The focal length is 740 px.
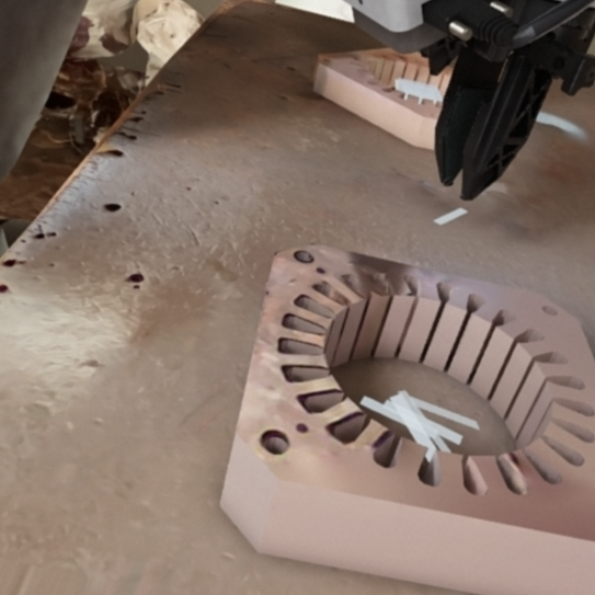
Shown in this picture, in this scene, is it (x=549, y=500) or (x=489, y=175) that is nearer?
(x=549, y=500)

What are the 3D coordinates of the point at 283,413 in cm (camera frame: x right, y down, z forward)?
(-0.4, 3.5, 22.3)

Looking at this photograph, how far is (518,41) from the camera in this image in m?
0.24

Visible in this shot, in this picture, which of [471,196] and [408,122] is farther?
[408,122]

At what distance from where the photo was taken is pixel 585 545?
0.21 metres

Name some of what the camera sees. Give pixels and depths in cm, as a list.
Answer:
- empty stator core (551,514): 21.2 cm

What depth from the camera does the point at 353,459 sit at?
21.4cm

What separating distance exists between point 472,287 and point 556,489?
105mm

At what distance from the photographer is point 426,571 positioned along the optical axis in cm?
22.0

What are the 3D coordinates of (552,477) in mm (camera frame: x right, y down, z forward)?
(80, 56, 229)

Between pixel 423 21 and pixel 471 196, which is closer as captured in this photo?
pixel 423 21

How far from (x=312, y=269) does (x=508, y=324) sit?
0.264 feet

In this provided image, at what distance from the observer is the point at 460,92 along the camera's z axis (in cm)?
34.1

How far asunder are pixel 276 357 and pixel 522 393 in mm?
100

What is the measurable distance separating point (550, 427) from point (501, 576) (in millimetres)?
52

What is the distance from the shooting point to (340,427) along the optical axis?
0.740 feet

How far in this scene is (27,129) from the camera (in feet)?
1.51

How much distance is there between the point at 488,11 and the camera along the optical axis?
251 millimetres
